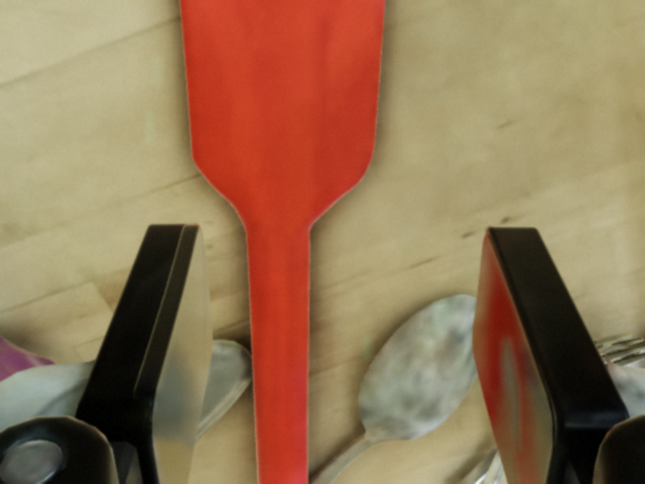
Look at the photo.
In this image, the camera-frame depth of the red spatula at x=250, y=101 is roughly 213 millimeters.
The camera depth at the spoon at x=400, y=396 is 270 millimeters.
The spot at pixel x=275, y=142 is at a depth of 220 millimeters.
